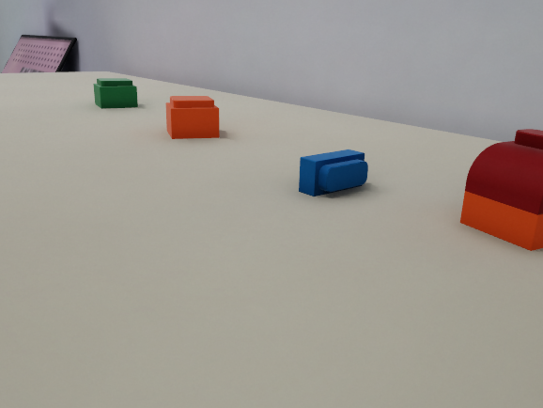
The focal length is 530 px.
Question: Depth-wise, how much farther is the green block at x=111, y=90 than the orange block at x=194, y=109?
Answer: 123mm

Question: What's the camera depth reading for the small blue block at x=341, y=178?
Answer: 229mm

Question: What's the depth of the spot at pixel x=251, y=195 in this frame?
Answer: 228mm

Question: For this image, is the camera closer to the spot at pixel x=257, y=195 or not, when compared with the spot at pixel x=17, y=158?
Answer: Yep

